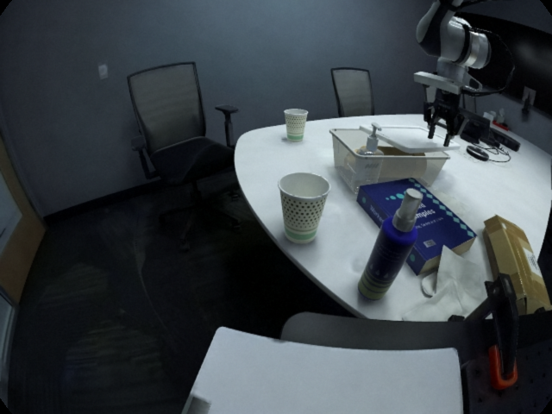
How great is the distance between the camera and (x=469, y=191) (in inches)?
23.03

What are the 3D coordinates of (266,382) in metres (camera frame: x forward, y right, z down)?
(0.120, -0.006, 0.114)

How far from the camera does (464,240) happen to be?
355 millimetres

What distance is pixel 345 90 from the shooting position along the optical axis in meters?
1.540

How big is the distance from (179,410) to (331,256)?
0.918 meters

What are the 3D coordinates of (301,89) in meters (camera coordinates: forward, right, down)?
(1.996, 0.242, -1.119)

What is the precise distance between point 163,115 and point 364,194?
1384 millimetres

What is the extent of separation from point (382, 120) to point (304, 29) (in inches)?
48.92

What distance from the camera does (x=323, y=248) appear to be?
0.420 meters

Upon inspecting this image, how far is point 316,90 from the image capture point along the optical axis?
2064mm

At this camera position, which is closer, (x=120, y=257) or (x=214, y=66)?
(x=120, y=257)

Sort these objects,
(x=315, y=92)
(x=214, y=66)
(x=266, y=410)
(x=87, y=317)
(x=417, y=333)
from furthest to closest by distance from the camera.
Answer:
(x=315, y=92), (x=214, y=66), (x=87, y=317), (x=417, y=333), (x=266, y=410)

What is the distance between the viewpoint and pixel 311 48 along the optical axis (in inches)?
70.28

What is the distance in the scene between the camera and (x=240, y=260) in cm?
131.3

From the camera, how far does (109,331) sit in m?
0.868

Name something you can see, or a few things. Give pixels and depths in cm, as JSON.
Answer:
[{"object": "chair", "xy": [357, 93], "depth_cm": 162.0}, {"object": "paper cup", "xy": [302, 198], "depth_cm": 35.4}, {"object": "blue spray bottle", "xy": [379, 260], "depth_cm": 27.6}]

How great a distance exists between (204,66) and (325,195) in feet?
5.642

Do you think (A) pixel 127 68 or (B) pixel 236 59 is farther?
(B) pixel 236 59
